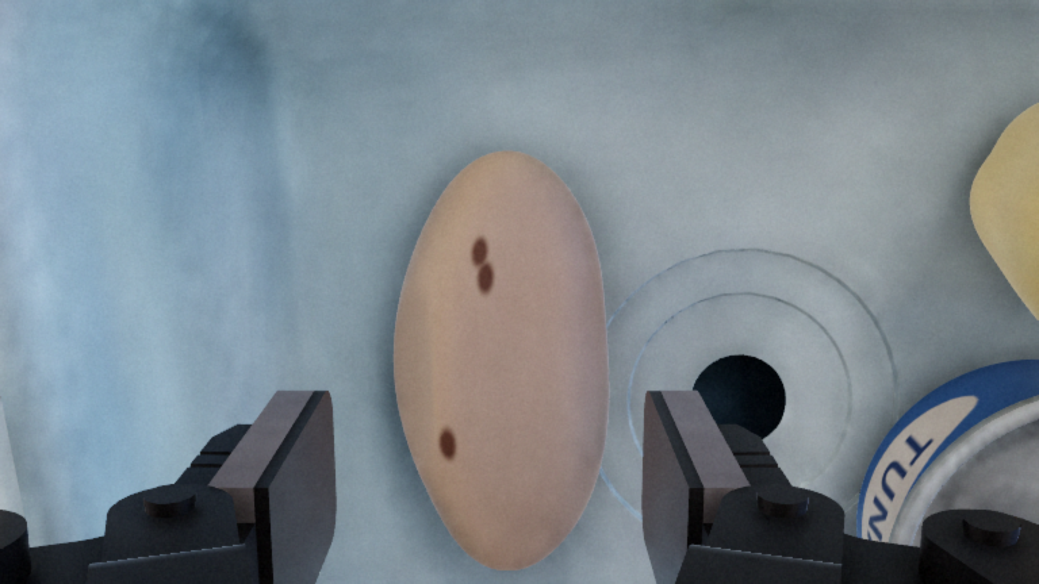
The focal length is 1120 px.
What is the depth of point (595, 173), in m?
0.20
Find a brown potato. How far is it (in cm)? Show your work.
Location: (533, 322)
Edges: (491, 152), (510, 570)
Span in the image = sqrt((510 - 491)**2 + (570 - 152)**2) = 418 px
Real span ~ 7.1 cm
Distance = focal length * real span / span in the image = 1120 * 7.1 / 418 = 19.0 cm
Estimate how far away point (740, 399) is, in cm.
23.6
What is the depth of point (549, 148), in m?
0.20
